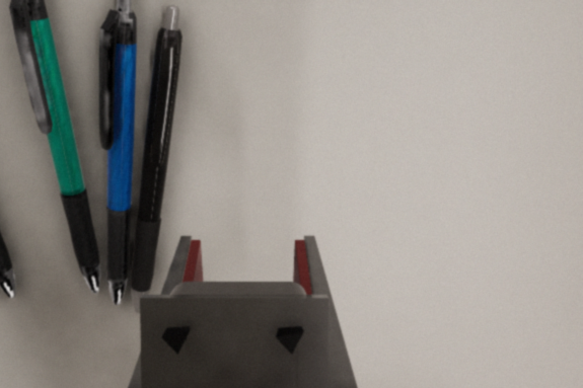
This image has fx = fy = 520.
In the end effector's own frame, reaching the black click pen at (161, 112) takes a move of one inch to the left, two inches up and two inches forward.
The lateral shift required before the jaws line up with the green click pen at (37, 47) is three inches to the left.
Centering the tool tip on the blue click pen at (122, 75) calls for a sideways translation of two inches to the left.
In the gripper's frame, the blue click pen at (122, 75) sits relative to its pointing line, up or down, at two inches up.
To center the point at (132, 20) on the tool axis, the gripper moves two inches to the left and three inches up.
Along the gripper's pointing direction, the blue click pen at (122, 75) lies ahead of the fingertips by two inches.
